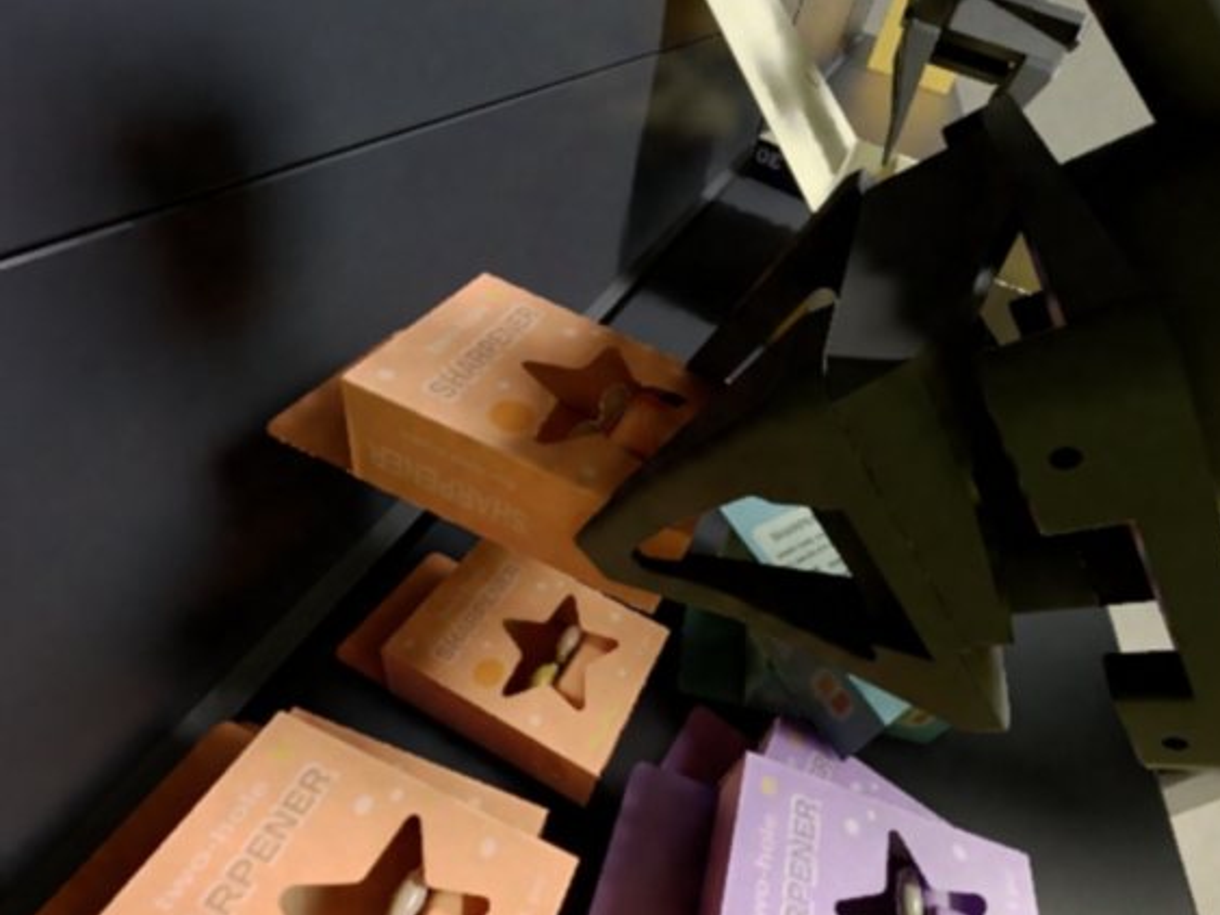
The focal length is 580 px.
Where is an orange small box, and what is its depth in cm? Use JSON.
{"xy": [512, 421], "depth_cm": 11.9}
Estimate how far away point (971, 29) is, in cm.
33.8
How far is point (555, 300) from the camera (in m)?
0.335
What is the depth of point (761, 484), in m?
0.075
